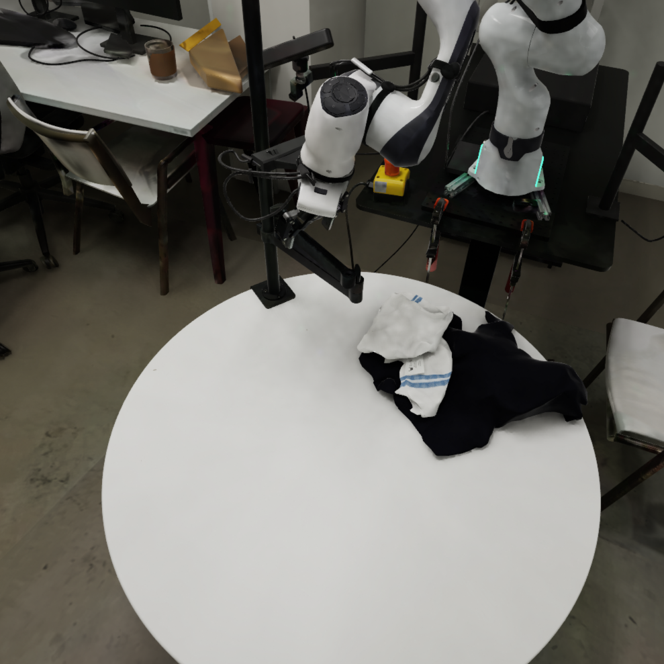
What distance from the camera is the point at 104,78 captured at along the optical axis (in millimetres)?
2034

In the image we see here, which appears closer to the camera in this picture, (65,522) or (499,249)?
(499,249)

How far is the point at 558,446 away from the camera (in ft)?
3.437

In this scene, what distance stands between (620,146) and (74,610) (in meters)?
1.948

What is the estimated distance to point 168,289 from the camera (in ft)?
7.565

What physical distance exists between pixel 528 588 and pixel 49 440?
155.7 centimetres

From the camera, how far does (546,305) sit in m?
2.290

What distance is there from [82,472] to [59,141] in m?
1.041

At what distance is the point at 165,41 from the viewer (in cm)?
199.1

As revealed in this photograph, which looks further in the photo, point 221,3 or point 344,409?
point 221,3

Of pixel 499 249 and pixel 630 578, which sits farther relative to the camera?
pixel 630 578

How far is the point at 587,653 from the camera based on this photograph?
1461mm

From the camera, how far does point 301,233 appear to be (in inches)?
42.81

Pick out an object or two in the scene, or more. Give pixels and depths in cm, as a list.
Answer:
- white cloth (413,335): 113.0 cm
- black cloth (499,399): 103.8 cm
- yellow emergency stop box (399,194): 130.2 cm

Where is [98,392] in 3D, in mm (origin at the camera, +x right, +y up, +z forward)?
(-799, -204, 1990)

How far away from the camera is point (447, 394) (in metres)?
1.108

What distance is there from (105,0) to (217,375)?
172.7 cm

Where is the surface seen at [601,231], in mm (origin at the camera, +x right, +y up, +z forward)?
(631, 233, 1263)
